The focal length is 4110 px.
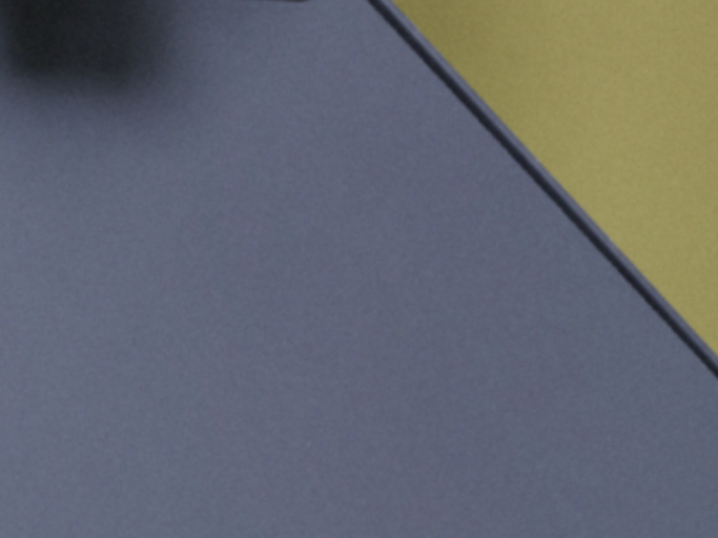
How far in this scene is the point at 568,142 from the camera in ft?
10.003

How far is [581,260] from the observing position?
1.332 meters

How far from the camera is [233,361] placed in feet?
4.008

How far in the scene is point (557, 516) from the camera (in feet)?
4.271

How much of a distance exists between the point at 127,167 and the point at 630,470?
0.717 ft

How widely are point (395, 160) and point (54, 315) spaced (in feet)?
0.496

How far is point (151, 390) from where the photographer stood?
1.198m

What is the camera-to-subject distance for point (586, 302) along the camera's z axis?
4.361ft

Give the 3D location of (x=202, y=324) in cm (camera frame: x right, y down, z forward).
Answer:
(-4.6, 1.6, 121.6)

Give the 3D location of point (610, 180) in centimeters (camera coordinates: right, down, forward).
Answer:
(18.8, -6.6, 307.2)

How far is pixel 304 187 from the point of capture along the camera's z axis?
49.39 inches

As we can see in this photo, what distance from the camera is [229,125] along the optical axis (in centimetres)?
123.8

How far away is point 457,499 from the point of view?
1.274 meters

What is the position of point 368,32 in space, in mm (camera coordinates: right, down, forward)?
(3, -74, 1286)

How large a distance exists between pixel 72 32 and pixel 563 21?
1886 mm
